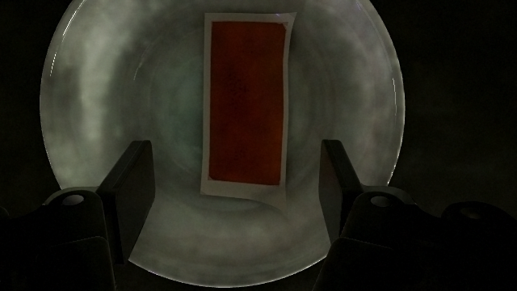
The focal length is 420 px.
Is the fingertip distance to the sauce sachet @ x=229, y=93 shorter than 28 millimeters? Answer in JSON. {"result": false}
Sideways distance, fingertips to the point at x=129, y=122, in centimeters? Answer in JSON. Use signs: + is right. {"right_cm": -4.7}
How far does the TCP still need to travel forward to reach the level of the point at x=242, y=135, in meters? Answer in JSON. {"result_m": 0.033}
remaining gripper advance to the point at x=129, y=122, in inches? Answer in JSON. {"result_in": 1.4}
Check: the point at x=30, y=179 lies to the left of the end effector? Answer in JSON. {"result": true}
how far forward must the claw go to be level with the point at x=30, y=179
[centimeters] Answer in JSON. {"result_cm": 4.0}
